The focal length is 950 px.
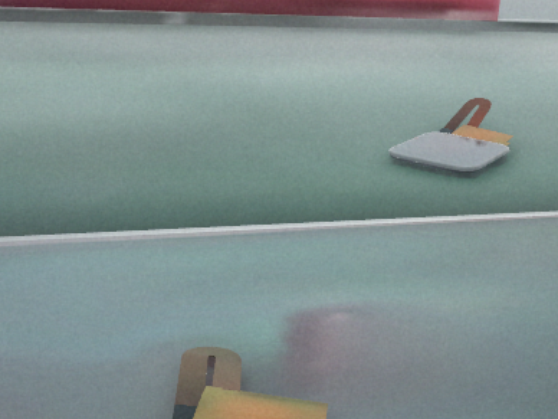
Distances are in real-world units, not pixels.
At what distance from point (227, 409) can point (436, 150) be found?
0.697 feet

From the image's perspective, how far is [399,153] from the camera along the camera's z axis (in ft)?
1.140

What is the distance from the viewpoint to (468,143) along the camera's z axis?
1.203 ft

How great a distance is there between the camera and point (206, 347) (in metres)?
0.187

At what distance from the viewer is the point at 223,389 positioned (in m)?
0.167

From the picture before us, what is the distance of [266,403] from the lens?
0.535ft

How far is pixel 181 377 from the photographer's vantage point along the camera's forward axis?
0.568ft

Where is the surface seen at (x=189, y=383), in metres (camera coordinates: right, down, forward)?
(-0.016, 0.031, 0.171)

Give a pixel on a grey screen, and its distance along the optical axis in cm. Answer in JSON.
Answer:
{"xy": [468, 156], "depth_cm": 34.9}

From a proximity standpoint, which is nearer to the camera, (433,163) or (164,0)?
(433,163)

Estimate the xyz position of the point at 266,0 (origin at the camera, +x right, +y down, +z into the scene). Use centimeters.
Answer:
(-0.8, -14.2, 65.3)

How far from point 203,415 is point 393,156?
0.204m

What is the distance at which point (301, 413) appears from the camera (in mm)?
161

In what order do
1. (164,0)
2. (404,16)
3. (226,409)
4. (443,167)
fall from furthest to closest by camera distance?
(404,16), (164,0), (443,167), (226,409)

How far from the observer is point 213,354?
7.23 inches

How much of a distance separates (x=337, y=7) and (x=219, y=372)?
1.712 feet

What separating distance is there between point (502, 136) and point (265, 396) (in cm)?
24.0

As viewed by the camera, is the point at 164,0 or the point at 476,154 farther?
the point at 164,0
